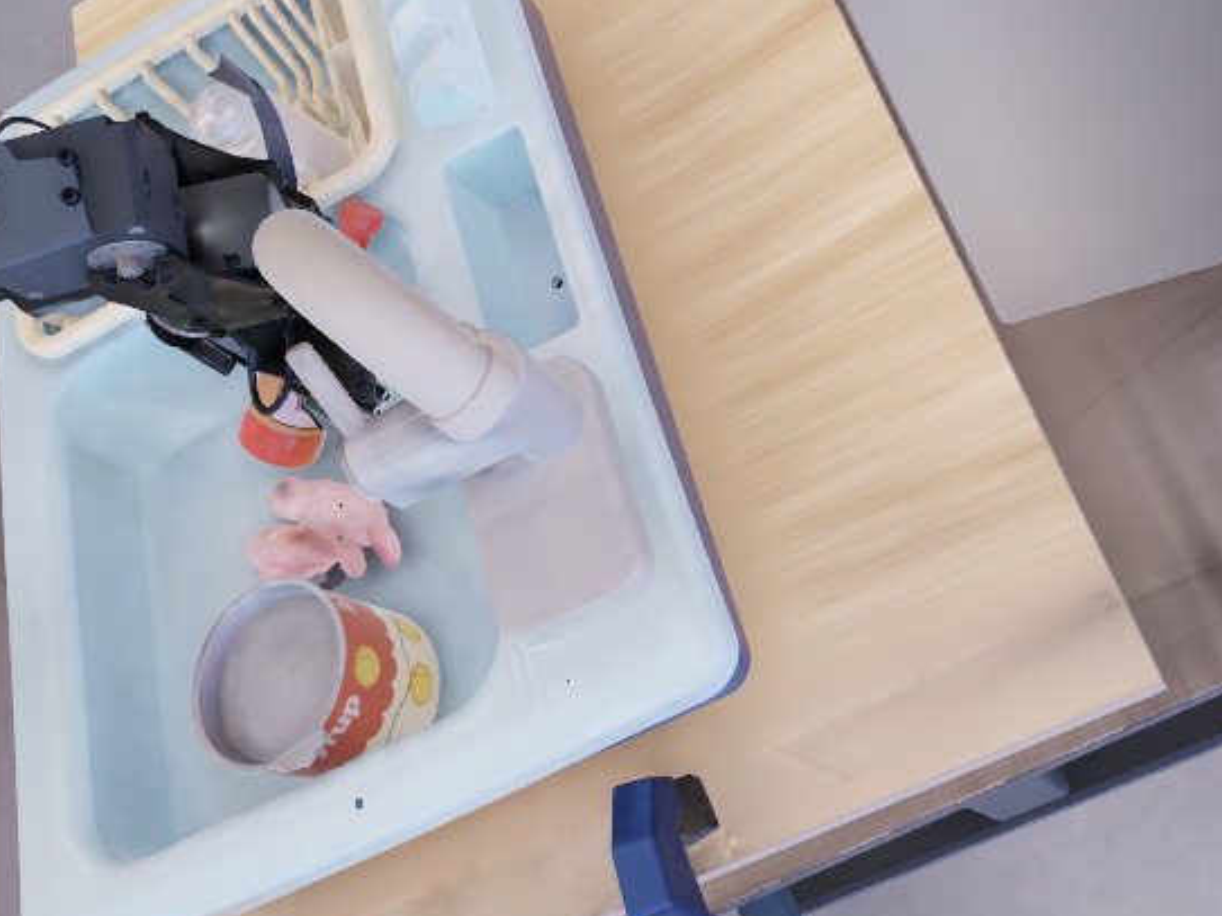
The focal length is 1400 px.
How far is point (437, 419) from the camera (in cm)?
30.9
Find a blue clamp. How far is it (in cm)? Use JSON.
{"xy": [662, 881], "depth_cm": 43.2}
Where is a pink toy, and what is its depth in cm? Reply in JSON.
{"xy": [293, 550], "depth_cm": 53.6}
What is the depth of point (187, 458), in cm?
60.1
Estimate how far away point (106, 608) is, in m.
0.543
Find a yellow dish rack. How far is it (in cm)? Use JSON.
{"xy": [347, 50], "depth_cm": 57.0}
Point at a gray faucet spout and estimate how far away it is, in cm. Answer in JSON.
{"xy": [327, 282], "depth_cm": 30.3}
